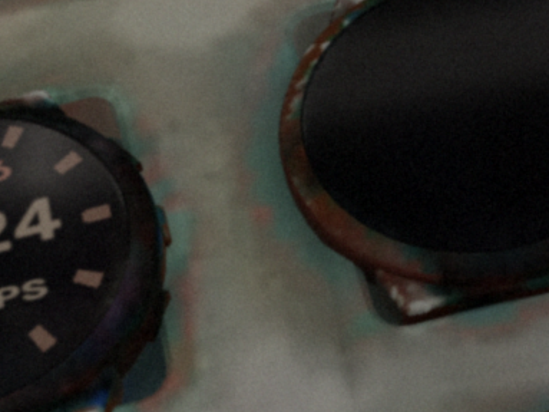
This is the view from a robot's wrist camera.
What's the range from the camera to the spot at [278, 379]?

181 millimeters.

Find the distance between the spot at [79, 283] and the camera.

185 millimeters.

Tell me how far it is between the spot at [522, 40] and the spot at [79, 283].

71 millimeters.

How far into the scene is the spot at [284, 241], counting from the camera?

193 millimeters.

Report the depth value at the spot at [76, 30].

220 millimeters.

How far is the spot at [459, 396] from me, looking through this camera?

176 millimeters.

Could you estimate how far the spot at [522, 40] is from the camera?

200 millimeters.

